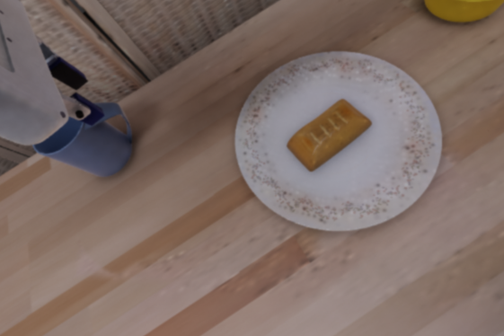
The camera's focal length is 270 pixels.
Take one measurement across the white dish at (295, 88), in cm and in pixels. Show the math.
Physical size ≈ 25.2 cm
Edge pixels: (235, 141), (442, 141)
Size in the image = 442 − 235 = 207 px
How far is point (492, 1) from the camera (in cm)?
34.5
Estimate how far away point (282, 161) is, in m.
0.360
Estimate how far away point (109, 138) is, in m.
0.386
